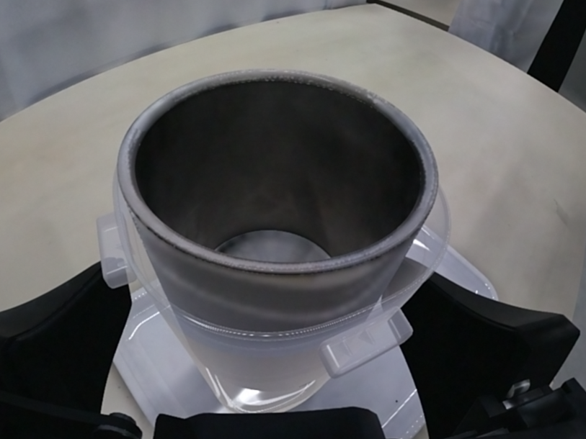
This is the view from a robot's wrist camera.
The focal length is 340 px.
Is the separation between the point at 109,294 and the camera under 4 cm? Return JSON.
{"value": false}
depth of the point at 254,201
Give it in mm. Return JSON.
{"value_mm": 127}
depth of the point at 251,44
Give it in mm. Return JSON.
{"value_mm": 542}
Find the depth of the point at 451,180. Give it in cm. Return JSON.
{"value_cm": 35.2}
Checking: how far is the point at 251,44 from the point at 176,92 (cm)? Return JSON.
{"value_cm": 53.7}
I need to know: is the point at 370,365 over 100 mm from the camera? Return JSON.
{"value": true}
